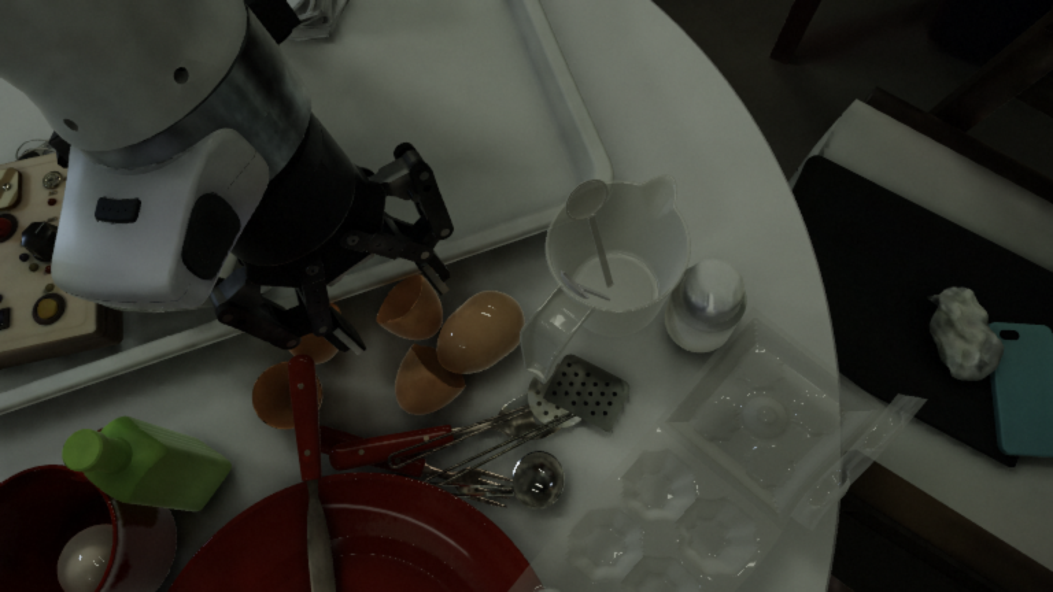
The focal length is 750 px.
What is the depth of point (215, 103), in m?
0.274
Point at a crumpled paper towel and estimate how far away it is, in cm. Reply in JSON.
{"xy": [964, 313], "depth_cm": 79.4}
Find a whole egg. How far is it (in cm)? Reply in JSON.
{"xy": [475, 319], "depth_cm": 47.3}
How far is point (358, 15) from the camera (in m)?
0.612
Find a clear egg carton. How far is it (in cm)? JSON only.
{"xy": [745, 458], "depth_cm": 45.9}
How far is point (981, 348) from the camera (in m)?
0.782
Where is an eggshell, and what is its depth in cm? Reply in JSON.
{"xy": [425, 380], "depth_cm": 46.3}
